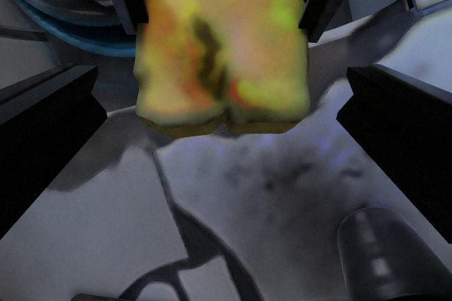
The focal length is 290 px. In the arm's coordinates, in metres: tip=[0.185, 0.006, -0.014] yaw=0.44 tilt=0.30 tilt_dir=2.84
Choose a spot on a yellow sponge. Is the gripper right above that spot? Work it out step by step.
Yellow sponge: pixel (227, 32)
Spot straight below the gripper: (226, 80)
Offset right in the image ≈ -0.003 m
Offset up in the image ≈ 0.021 m
Image right, in the arm's axes = (cos(yaw), sin(yaw)) = (cos(0.44), sin(0.44)) = (0.905, 0.426)
Image up, in the arm's axes = (-sin(yaw), cos(yaw)) = (-0.426, 0.905)
Move = offset right × image right + offset up × image up = -0.003 × (0.905, 0.426) + 0.021 × (-0.426, 0.905) = (-0.012, 0.018) m
Target = tip + move = (0.185, 0.006) + (-0.012, 0.018) = (0.173, 0.024) m
Length of the move = √((-0.012)² + 0.018²) = 0.022 m
Lined up (within 0.02 m)? 0.022 ≥ 0.02, so no
